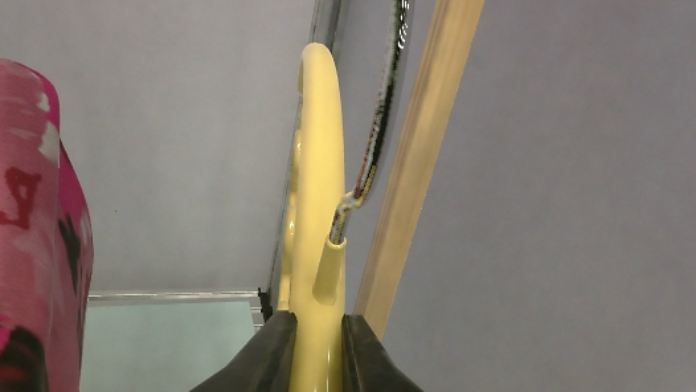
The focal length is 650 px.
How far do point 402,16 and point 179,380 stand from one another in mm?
695

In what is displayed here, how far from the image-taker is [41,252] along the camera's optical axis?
29.9 cm

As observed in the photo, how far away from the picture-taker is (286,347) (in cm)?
11.4

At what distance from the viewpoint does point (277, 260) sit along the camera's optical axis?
0.807 metres

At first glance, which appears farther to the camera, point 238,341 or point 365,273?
point 238,341

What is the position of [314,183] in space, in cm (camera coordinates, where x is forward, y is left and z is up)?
(16.1, 0.8, 0.3)

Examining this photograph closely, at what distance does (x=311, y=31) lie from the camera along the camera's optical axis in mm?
665

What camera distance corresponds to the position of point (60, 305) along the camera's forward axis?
13.41 inches

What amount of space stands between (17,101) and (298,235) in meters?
0.258

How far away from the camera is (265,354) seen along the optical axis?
10.9cm

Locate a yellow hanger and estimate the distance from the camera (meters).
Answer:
(315, 154), 0.170 meters

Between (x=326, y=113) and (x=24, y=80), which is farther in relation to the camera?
(x=24, y=80)

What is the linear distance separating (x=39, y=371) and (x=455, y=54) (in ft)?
0.671

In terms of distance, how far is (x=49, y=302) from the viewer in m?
0.290

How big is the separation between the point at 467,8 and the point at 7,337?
211mm

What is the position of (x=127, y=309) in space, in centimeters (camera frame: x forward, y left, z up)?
(78.0, 26.4, -13.5)

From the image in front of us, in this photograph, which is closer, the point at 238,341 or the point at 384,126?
the point at 384,126

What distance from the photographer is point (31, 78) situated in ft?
1.174
